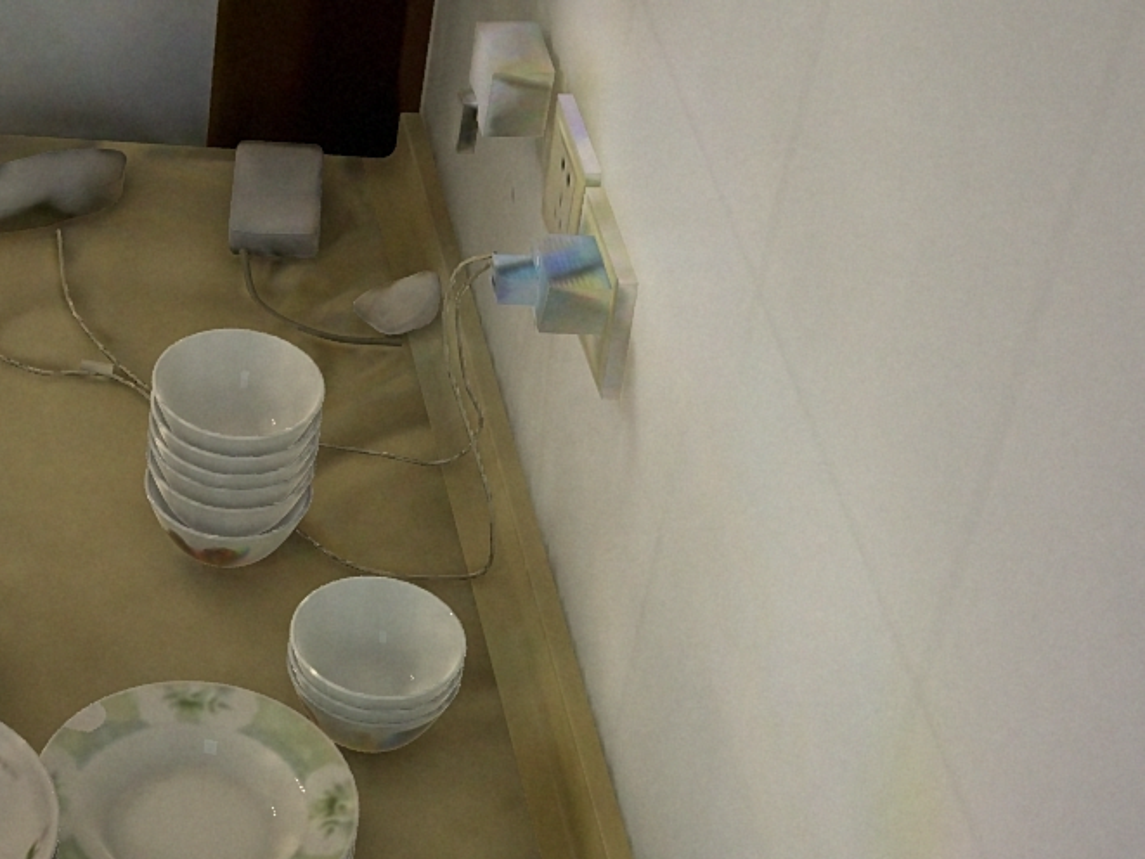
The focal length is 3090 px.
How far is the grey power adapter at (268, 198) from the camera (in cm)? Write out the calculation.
Physical size ≈ 6.9 cm
Edge pixels: (232, 197), (320, 201)
Size in pixels = √((320 − 232)² + (201 − 197)²) = 88 px
Distance = focal length × physical size ÷ size in pixels = 3090 × 6.9 ÷ 88 = 242.3 cm
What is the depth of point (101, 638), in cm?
209.0
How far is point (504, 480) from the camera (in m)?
2.169
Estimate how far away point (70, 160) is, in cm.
244.7
